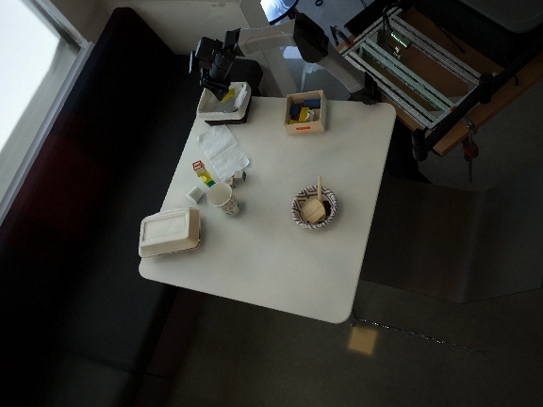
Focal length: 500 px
Which of the two, the patterned paper cup at pixel (220,200) or the surface at (534,277), is further from the camera? Answer: the patterned paper cup at pixel (220,200)
Distance of the wooden box at pixel (302,128) from the lens (metres)? A rough figure will do. Answer: roughly 1.7m
Looking at this photo, what's the depth of the patterned paper bowl at pixel (297,212) (metres)? A rough figure will do. Answer: roughly 1.6m
Work out how far the surface at (308,394) is from the camera's viewpoint. I need it in metres. A rough figure will do. Answer: roughly 2.1m
Looking at this photo, would you say the surface at (142,211) is nearer to the camera than the takeout clamshell box at pixel (156,229)? (Y/N) Answer: N
what is distance of the white folded napkin at pixel (212,144) to the camera
I need it in metres. A rough figure will do. Answer: roughly 1.9m
What's the depth of the surface at (419,140) in this frame (metres)? A rough figure will do. Answer: roughly 1.2m
Is the surface at (62,228) less than 0.97m from the camera? (Y/N) Answer: N
